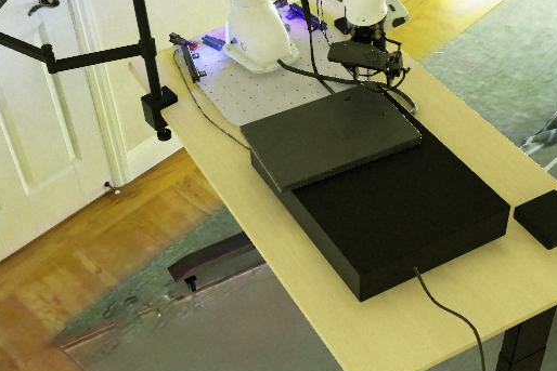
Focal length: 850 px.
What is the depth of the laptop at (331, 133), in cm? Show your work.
True span ≈ 34.3 cm
Edge pixels: (259, 160), (397, 110)
Span in the image = √((397 − 259)² + (160 − 110)²) = 147 px
Depth = focal length × true span / span in the image = 850 × 34.3 / 147 = 198.3 cm
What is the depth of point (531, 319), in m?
1.788
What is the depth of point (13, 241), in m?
3.082
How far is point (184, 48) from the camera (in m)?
2.333
